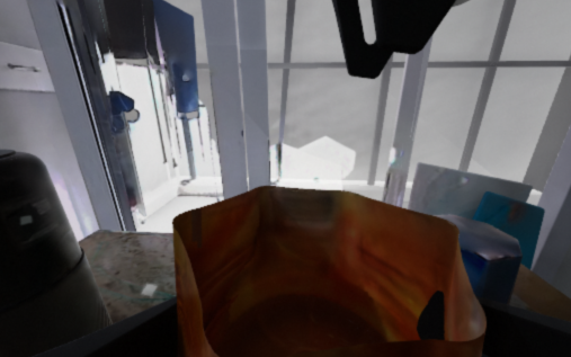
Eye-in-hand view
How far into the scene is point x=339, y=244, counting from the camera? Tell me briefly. I'd say 85 millimeters.
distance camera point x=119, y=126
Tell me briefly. Maybe 1230 millimeters.
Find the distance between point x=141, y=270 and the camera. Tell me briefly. Depth: 286 millimeters.
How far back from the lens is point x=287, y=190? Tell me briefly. Close to 74 millimeters.
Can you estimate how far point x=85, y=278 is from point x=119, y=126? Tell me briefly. Around 1372 millimeters.
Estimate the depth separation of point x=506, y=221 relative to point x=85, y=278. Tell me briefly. 458 millimeters farther.
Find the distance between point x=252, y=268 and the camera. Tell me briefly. That's 85 millimeters.
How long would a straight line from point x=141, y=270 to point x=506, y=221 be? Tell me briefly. The distance is about 898 millimeters.
